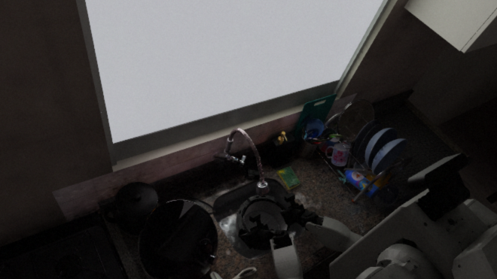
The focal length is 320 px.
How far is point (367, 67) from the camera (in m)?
1.538
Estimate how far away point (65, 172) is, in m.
0.980
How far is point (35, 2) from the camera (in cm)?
59.5
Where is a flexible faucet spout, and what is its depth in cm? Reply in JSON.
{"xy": [261, 191], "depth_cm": 124.8}
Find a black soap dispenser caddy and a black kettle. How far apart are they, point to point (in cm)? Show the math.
Black soap dispenser caddy: pixel (275, 155), depth ≈ 155.5 cm
Black kettle: pixel (141, 204), depth ≈ 112.6 cm
Offset in the image plane ≈ 54.0 cm
Depth offset = 155.5 - 112.6 = 42.9 cm
Straight-line distance = √(offset in the image plane² + depth offset²) = √(54.0² + 42.9²) = 69.0 cm
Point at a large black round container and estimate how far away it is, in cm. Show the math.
Location: (166, 247)
Opposite edges: (137, 245), (218, 245)
Size in pixels = 218 - 137 = 81 px
Real size ≈ 25.2 cm
Depth = focal length × real size / size in pixels = 320 × 25.2 / 81 = 99.6 cm
